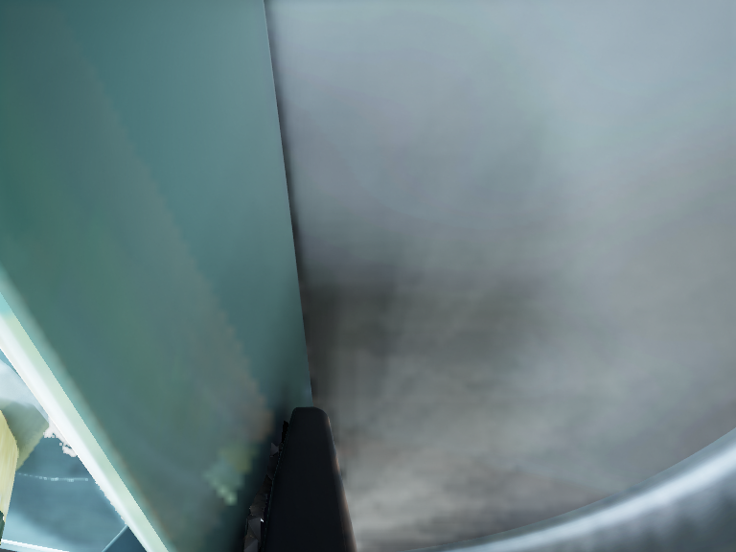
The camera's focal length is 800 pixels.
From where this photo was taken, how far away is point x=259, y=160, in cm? 6.2
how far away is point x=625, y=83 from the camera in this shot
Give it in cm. 7.7
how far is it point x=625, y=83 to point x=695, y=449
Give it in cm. 7.8
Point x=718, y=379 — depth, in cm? 11.5
